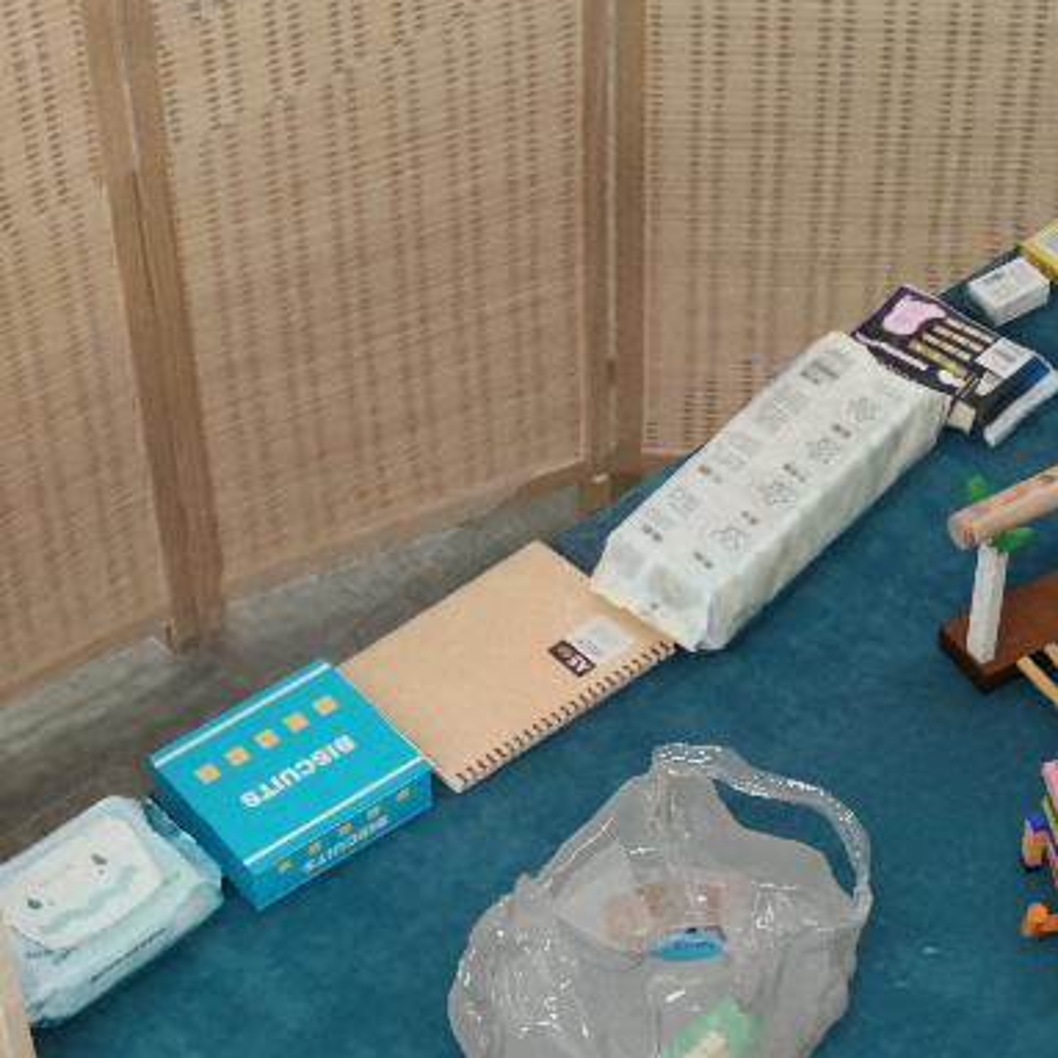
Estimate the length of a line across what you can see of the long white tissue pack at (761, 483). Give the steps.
Actual size ≈ 12.7 cm
Opposite edges: (715, 435), (824, 549)
Apparent size = √((824 - 715)² + (549 - 435)²) = 158 px
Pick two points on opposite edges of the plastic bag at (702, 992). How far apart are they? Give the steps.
Actual size ≈ 24.0 cm
Opposite edges: (517, 883), (809, 1055)
Apparent size = √((809 - 517)² + (1055 - 883)²) = 339 px
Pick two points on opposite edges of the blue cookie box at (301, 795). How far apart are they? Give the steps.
Actual size ≈ 14.7 cm
Opposite edges: (244, 701), (341, 861)
Apparent size = √((341 - 244)² + (861 - 701)²) = 187 px
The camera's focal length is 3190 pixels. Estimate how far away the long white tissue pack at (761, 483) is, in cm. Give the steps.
Depth = focal length × actual size / apparent size = 3190 × 12.7 / 158 = 256.4 cm
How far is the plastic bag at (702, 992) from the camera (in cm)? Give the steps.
Depth = focal length × actual size / apparent size = 3190 × 24.0 / 339 = 225.8 cm
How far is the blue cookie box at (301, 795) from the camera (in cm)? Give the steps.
Depth = focal length × actual size / apparent size = 3190 × 14.7 / 187 = 250.8 cm
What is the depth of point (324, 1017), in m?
2.270
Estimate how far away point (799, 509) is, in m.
2.526
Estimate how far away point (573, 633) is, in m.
2.504
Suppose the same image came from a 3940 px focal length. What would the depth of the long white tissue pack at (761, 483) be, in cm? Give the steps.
Depth = focal length × actual size / apparent size = 3940 × 12.7 / 158 = 316.7 cm
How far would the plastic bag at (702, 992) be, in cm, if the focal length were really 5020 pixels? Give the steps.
Depth = focal length × actual size / apparent size = 5020 × 24.0 / 339 = 355.4 cm
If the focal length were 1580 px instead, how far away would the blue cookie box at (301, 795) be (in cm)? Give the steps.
Depth = focal length × actual size / apparent size = 1580 × 14.7 / 187 = 124.2 cm
